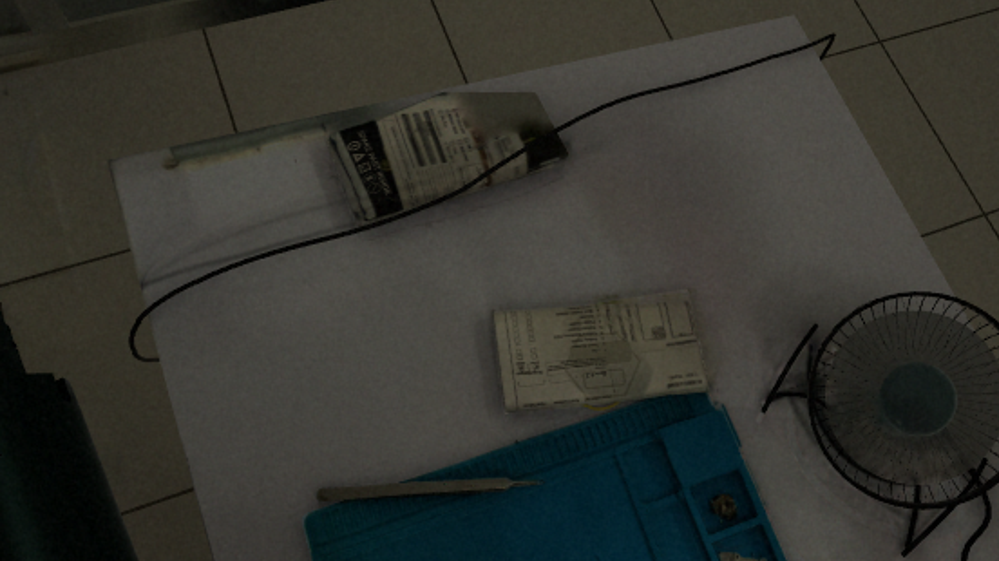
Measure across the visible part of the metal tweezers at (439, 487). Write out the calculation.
Real size ≈ 15.4 cm
Endpoints: (316, 495), (542, 482)
Apparent size = √((542 − 316)² + (495 − 482)²) = 226 px
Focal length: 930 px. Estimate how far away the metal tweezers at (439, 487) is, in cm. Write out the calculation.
Depth = focal length × real size / apparent size = 930 × 15.4 / 226 = 63.4 cm
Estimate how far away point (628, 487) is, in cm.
66.3
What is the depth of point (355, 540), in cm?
62.4
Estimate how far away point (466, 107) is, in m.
0.740
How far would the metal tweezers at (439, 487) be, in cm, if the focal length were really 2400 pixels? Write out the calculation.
Depth = focal length × real size / apparent size = 2400 × 15.4 / 226 = 163.5 cm
